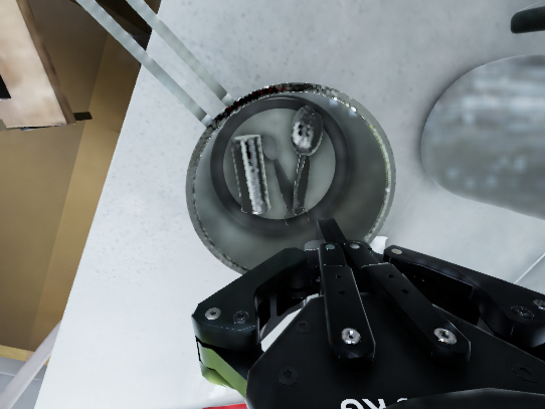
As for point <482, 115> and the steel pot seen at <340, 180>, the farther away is the steel pot seen at <340, 180>.
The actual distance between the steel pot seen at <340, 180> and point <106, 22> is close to 25.1 cm.
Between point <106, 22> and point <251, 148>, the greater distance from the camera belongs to point <251, 148>.
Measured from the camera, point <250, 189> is 26.3 cm away.
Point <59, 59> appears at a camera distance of 97.8 cm.
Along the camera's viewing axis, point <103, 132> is 109.5 cm out.
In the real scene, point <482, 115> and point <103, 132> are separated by 130.5 cm, point to point.
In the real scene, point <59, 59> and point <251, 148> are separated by 121.4 cm, point to point.
